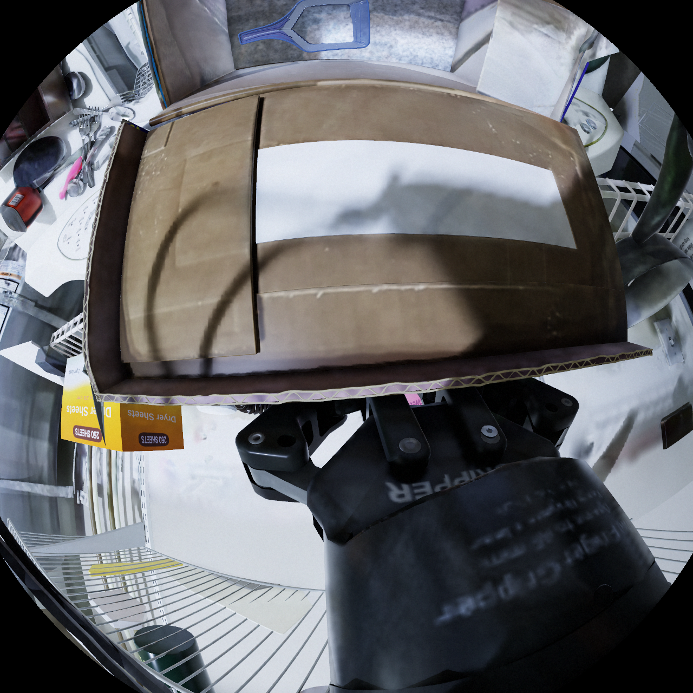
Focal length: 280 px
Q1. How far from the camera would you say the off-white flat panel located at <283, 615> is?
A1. About 25.5 centimeters.

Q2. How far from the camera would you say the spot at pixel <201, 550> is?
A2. About 43.9 centimeters.

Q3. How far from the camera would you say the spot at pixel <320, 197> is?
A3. About 10.1 centimeters.

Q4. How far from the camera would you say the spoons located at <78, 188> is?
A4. About 29.8 centimeters.

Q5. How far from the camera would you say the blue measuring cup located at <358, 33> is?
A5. About 16.1 centimeters.

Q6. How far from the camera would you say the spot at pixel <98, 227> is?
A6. About 8.8 centimeters.

